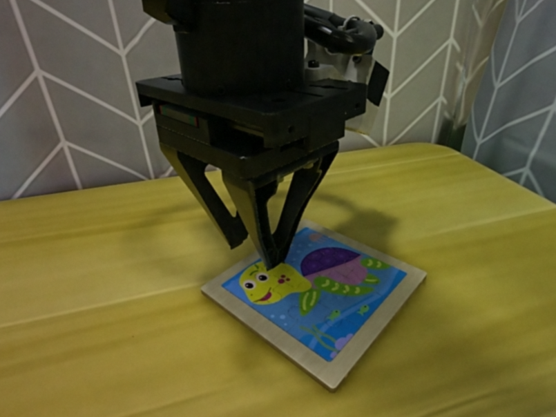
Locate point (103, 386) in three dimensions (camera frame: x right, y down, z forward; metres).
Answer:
(-0.088, 0.090, 0.191)

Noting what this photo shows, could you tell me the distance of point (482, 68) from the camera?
1.588 ft

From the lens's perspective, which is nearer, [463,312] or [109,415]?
[109,415]

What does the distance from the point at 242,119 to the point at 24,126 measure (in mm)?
311

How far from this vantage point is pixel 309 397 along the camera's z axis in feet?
0.591

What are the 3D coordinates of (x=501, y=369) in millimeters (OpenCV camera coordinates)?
(115, 83, 186)

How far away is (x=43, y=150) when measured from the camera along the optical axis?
0.361m

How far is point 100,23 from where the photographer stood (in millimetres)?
329

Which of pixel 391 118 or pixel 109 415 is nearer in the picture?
pixel 109 415

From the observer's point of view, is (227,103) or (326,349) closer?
(227,103)

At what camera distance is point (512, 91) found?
1.259ft

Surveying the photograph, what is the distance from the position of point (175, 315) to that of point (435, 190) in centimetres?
26.2

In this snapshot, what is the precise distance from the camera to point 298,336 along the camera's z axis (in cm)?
20.5

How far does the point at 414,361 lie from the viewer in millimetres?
193

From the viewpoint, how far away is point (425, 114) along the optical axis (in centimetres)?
45.2

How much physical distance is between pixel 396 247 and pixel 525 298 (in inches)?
3.41

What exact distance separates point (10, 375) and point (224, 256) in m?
0.137

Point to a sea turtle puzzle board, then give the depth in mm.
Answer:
[374, 328], 206 mm
